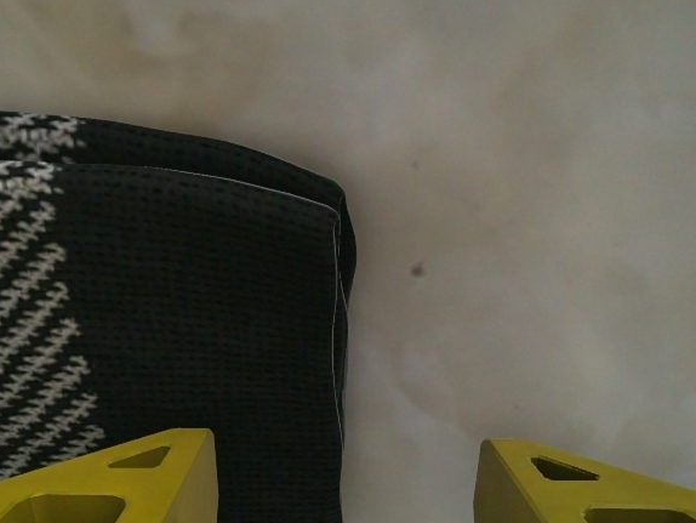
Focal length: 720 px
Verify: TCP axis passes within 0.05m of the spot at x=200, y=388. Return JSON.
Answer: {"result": true}
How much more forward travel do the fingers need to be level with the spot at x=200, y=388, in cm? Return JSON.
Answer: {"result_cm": 0.8}
